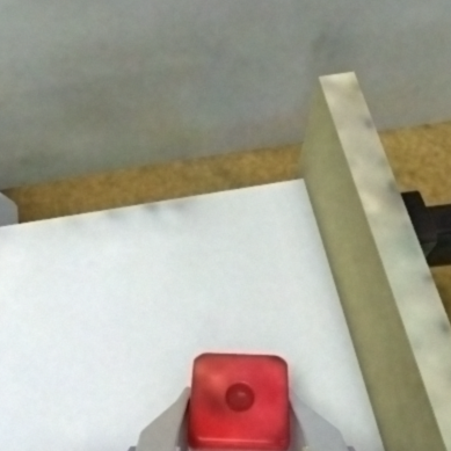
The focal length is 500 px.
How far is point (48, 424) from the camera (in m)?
0.225
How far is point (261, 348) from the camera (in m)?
0.240
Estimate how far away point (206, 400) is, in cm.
17.6
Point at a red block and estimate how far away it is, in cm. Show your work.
Pixel: (246, 411)
Endpoints: (188, 410), (289, 414)
Apparent span = √((289 − 188)² + (414 − 410)²) = 101 px
True span ≈ 3.5 cm
Distance from the camera = focal length × true span ÷ apparent span = 500 × 3.5 ÷ 101 = 17.3 cm
